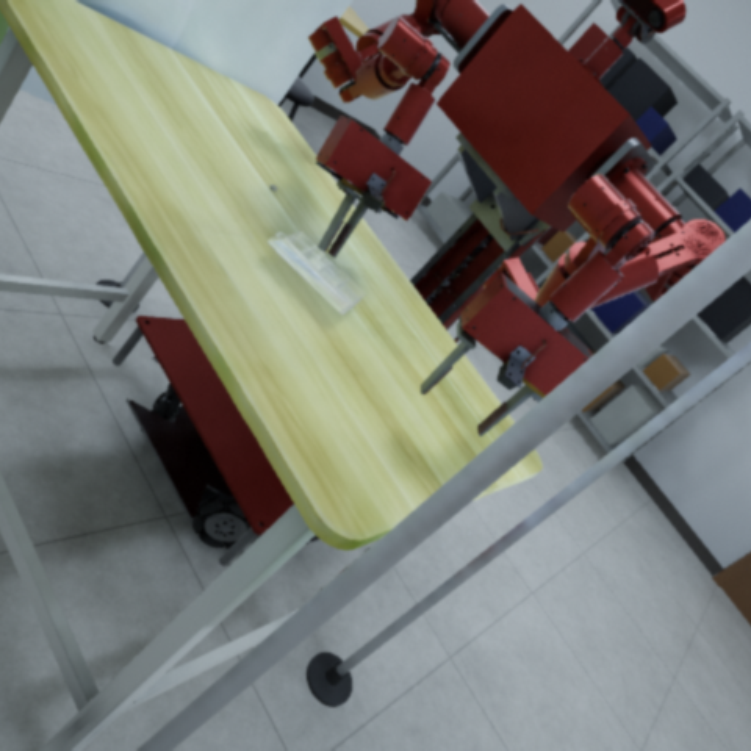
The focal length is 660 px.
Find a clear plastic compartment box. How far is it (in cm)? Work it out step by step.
Pixel: (301, 251)
Edges: (278, 231), (354, 305)
Size in the image = sqrt((354 - 278)^2 + (305 - 231)^2) = 106 px
Real size ≈ 16.6 cm
Distance = focal length * real size / size in the image = 660 * 16.6 / 106 = 103.4 cm
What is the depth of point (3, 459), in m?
1.27
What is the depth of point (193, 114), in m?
1.11
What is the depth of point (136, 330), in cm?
143.6
